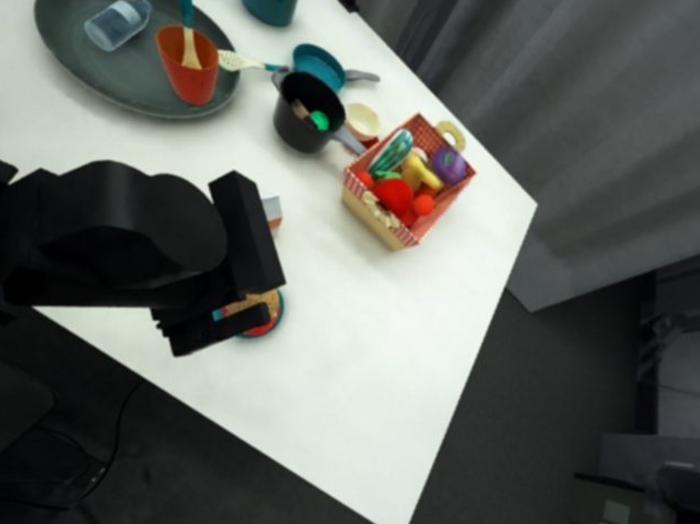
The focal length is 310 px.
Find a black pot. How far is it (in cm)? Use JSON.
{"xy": [330, 106], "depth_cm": 59.8}
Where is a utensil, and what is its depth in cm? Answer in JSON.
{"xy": [191, 59], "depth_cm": 49.3}
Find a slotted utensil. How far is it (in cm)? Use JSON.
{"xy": [242, 63], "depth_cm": 54.8}
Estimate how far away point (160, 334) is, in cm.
41.5
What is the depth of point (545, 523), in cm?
157.8
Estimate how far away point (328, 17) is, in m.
0.751
